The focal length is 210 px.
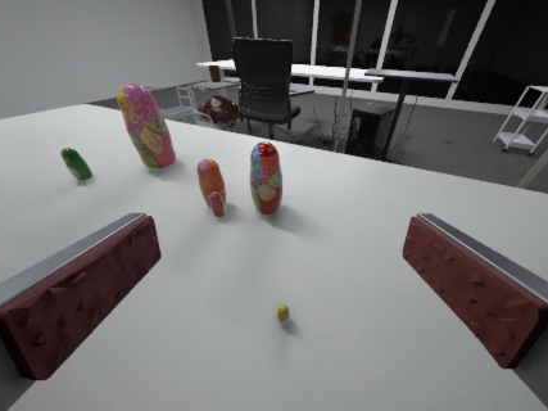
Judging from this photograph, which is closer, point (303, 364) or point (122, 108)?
point (303, 364)

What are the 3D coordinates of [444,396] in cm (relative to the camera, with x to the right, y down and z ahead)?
(15.7, 17.4, 17.8)

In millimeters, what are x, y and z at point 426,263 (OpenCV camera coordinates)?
(47, 18, 61)

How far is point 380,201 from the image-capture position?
40.5 cm

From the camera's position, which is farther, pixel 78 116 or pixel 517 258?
pixel 78 116

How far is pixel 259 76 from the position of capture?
150.6 cm

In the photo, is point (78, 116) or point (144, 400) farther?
point (78, 116)

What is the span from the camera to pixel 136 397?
0.199m

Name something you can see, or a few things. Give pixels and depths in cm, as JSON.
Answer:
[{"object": "orange doll", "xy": [208, 168], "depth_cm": 35.1}, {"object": "office chair", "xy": [262, 105], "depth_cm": 167.4}, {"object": "green doll", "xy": [73, 165], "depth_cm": 47.2}, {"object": "large pink doll", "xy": [155, 161], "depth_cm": 51.0}]

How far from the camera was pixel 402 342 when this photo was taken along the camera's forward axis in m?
0.214

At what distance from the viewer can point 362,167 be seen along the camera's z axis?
1.685ft

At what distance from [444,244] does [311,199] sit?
36.5 centimetres

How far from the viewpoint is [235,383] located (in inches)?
7.88

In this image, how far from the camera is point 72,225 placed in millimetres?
383

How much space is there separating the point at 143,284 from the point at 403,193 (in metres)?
0.479

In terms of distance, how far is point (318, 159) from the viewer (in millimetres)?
551

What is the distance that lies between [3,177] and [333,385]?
744mm

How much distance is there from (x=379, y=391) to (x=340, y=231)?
0.667 ft
